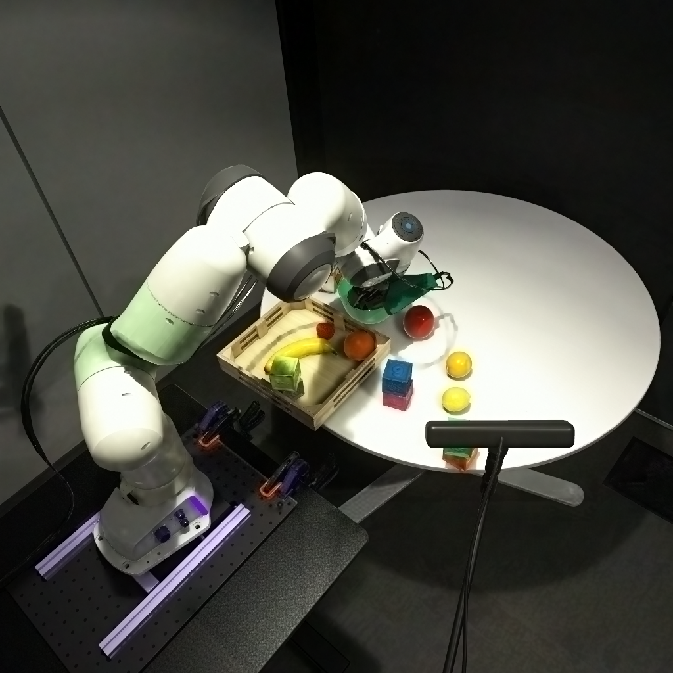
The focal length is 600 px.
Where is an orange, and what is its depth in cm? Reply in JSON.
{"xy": [357, 342], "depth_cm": 138.2}
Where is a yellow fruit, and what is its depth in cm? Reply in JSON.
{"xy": [449, 397], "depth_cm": 128.7}
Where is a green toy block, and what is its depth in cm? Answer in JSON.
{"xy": [285, 366], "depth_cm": 129.0}
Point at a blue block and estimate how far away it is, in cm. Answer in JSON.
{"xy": [399, 377], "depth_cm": 126.1}
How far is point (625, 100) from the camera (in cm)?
158.3
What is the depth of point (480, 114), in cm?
191.2
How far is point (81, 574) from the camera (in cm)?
109.0
